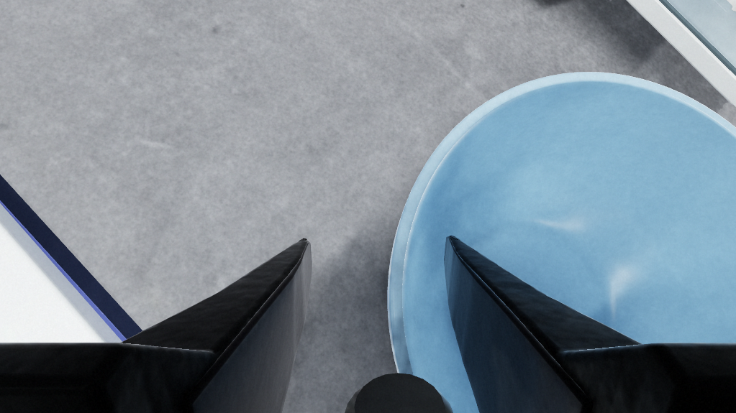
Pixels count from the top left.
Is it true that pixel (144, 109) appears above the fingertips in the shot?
Yes.
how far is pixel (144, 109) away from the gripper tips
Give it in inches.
4.0 inches.
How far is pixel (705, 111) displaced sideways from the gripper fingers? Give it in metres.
About 0.086 metres right.
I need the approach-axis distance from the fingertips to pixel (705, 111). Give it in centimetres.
Pixel (705, 111) is 1.6 centimetres ahead.
